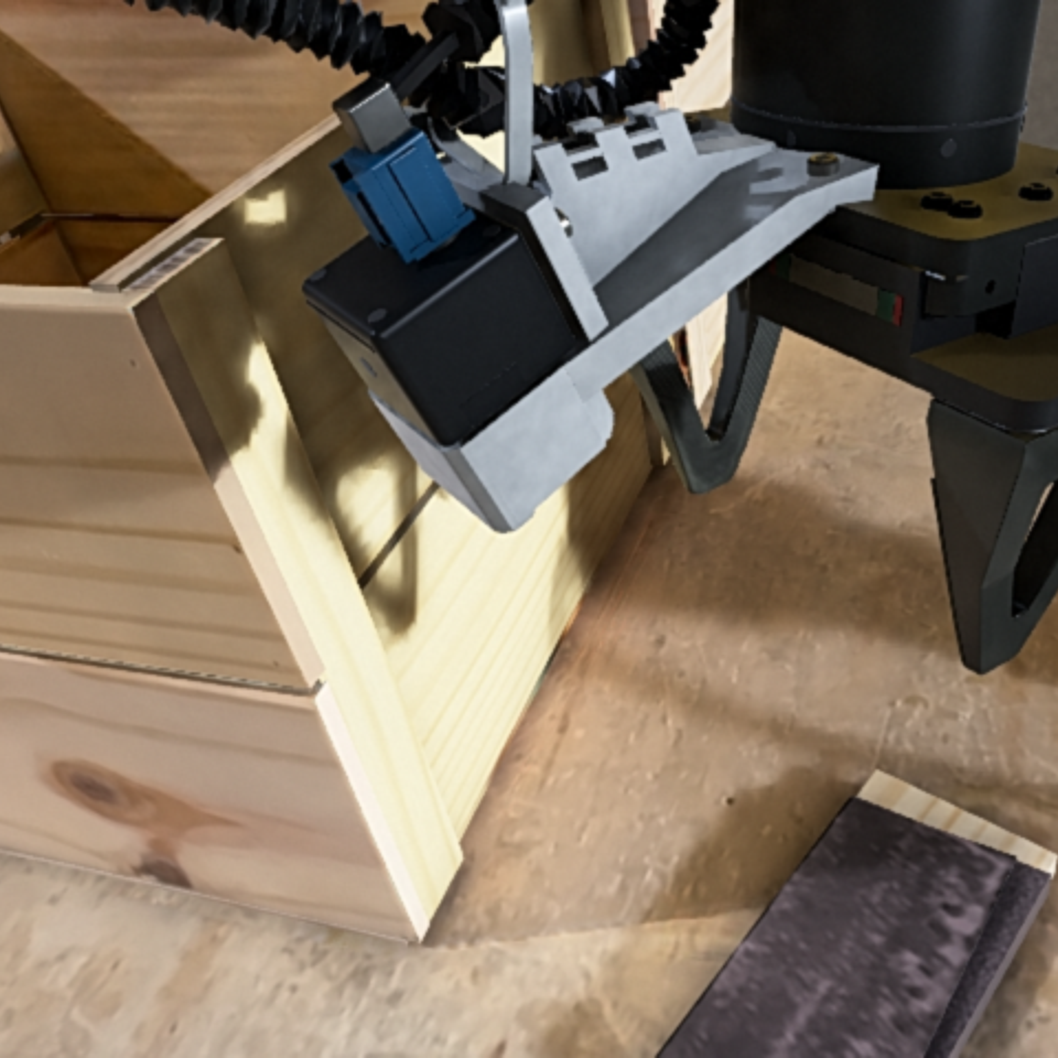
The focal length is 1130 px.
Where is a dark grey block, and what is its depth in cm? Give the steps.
Position in the image: (878, 973)
Opposite edges: (775, 895), (967, 1039)
Span in pixels = sqrt((967 - 775)**2 + (1039 - 895)**2) = 240 px
True span ~ 6.8 cm
Depth = focal length * true span / span in pixels = 1130 * 6.8 / 240 = 32.0 cm
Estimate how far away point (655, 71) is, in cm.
21.7
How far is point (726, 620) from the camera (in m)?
0.470
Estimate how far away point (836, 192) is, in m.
0.193
